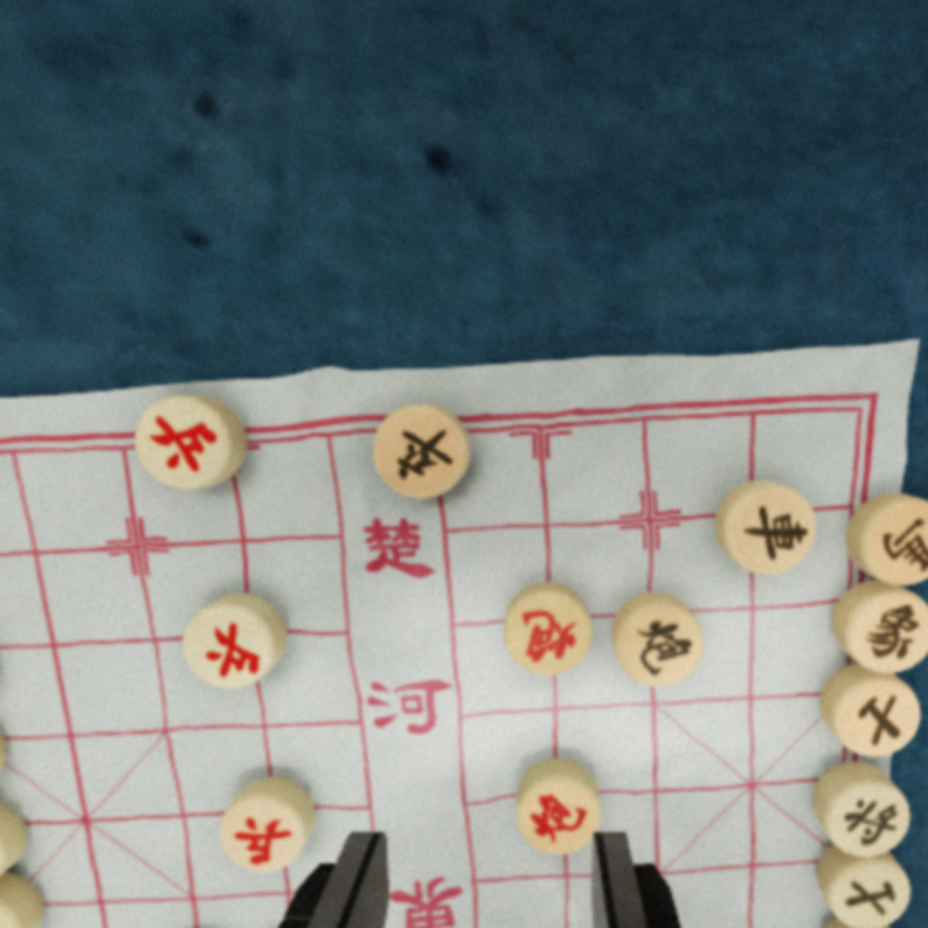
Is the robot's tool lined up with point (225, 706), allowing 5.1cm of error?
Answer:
no
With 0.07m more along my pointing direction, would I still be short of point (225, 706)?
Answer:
no
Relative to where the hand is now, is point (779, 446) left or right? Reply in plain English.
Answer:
To center on point (779, 446), the arm must translate right.
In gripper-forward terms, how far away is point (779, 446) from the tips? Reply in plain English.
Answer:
The fingertips would draw level with point (779, 446) after a forward move of 5.3cm.
